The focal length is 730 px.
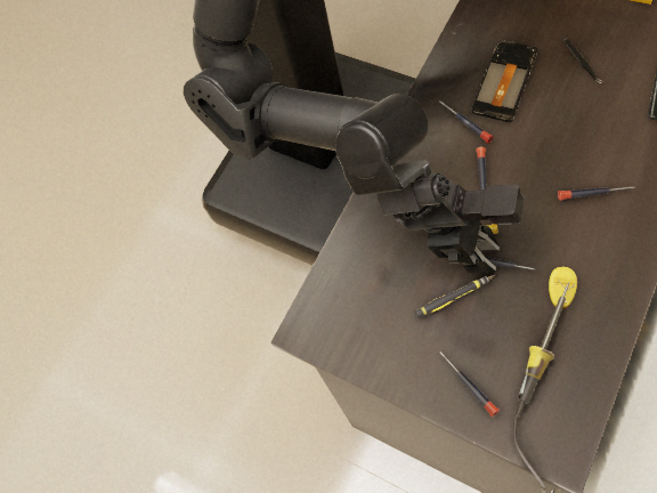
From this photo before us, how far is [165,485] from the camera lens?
6.013 ft

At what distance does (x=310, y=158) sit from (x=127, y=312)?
0.683 meters

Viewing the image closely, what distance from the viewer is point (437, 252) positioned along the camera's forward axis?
3.524 feet

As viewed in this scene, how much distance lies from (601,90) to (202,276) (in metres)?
1.194

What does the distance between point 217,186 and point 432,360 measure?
38.47 inches

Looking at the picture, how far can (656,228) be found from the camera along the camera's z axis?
45.14 inches

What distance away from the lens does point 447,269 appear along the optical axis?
1.169m

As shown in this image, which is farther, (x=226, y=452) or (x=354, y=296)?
(x=226, y=452)

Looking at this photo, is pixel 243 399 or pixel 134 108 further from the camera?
pixel 134 108

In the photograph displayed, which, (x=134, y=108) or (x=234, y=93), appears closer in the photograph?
(x=234, y=93)

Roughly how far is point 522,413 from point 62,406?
53.18 inches

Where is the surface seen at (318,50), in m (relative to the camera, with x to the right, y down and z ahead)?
(-0.021, -0.418, 1.571)

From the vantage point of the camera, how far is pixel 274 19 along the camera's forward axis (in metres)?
1.390

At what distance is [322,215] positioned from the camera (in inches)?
72.40

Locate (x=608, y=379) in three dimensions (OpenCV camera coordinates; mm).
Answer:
(403, 191, 1065)

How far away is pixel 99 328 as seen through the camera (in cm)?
203.7

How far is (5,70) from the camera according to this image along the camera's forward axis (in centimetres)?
248.4
